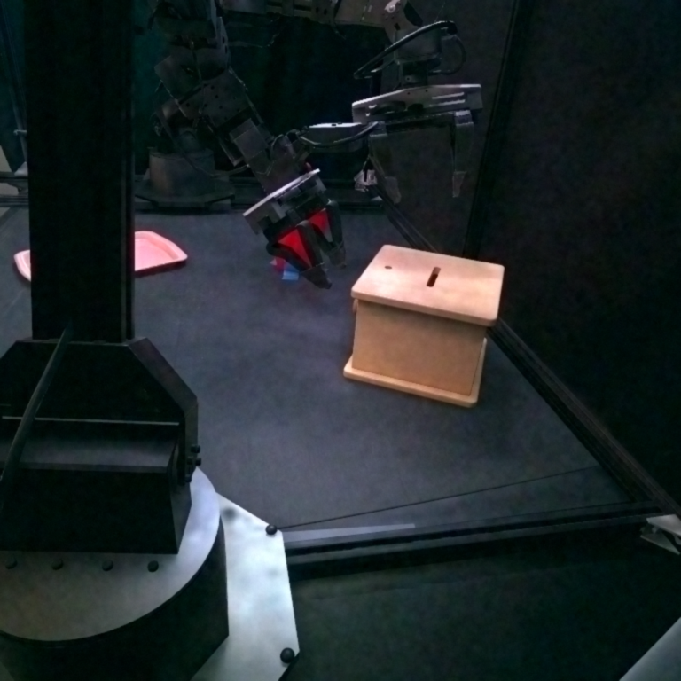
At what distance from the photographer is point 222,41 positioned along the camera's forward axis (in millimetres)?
444

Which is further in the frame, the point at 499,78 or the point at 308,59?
the point at 308,59

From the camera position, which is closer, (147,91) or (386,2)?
(386,2)

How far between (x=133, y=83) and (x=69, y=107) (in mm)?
32

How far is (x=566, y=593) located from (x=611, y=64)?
0.474 m

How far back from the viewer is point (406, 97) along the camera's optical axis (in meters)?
0.614

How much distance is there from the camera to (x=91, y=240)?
0.237 m

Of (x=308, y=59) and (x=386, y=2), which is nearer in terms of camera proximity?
(x=386, y=2)

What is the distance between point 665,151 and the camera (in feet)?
1.481

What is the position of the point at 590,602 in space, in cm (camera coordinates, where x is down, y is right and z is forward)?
(19.0, 18.2, 38.6)

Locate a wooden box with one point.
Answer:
(424, 342)

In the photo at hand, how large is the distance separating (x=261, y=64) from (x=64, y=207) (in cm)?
106.4

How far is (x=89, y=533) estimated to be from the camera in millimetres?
261

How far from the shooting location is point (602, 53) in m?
0.519

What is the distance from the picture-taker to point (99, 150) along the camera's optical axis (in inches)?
9.32

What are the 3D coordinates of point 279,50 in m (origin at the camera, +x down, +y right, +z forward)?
(-0.618, -0.130, 1.134)

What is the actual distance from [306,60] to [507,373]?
86.4cm

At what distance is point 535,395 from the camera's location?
0.605m
